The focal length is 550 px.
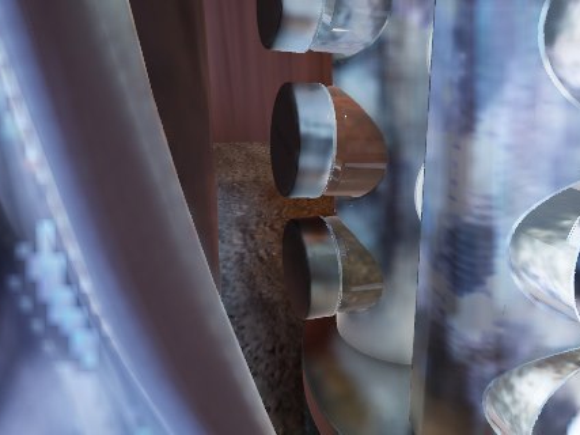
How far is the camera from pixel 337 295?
0.742 ft

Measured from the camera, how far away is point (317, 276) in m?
0.221

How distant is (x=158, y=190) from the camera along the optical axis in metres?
0.114

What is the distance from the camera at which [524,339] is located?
0.520 feet

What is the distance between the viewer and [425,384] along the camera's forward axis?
0.192 meters

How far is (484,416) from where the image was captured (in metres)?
0.178

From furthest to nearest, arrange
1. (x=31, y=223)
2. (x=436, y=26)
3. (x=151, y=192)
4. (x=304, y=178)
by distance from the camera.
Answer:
(x=304, y=178) > (x=31, y=223) > (x=436, y=26) > (x=151, y=192)

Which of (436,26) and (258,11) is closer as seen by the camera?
(436,26)

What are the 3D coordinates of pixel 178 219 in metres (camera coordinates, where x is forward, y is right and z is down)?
(0.122, -0.024, 0.000)

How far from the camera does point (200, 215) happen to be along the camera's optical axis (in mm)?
352

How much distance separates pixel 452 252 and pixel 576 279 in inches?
1.55

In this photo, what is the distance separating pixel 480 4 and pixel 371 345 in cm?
16.3

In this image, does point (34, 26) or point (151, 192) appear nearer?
point (34, 26)

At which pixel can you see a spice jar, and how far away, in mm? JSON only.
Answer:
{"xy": [328, 268], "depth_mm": 223}

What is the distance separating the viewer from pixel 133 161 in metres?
0.108

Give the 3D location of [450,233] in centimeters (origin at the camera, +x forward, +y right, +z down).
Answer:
(15.9, 4.6, 0.5)

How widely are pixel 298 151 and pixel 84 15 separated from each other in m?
0.103

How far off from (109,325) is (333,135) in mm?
117
